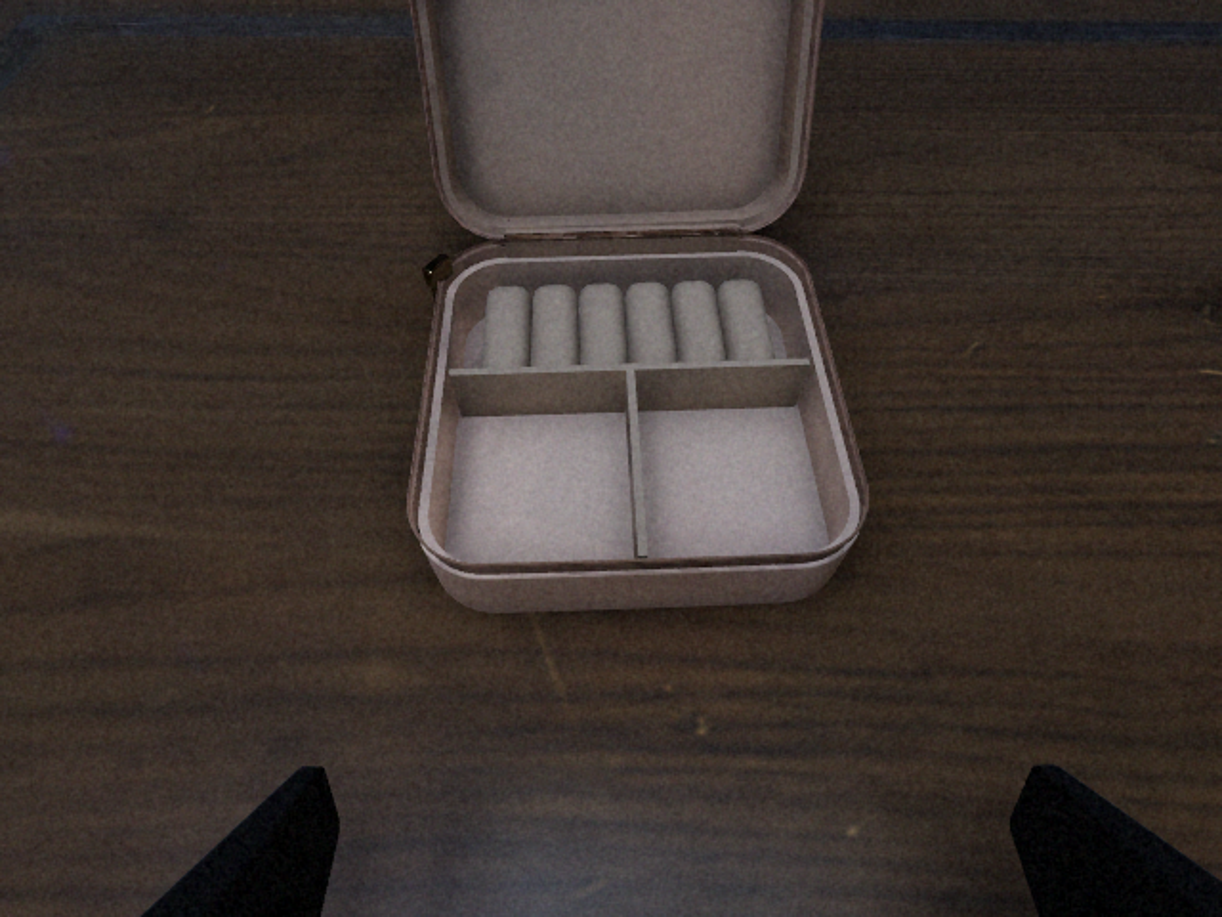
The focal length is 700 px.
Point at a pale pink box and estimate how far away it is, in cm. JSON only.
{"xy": [552, 398], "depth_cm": 18.1}
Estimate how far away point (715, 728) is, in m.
0.146
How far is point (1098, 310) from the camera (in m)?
0.212
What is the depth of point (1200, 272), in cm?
22.1
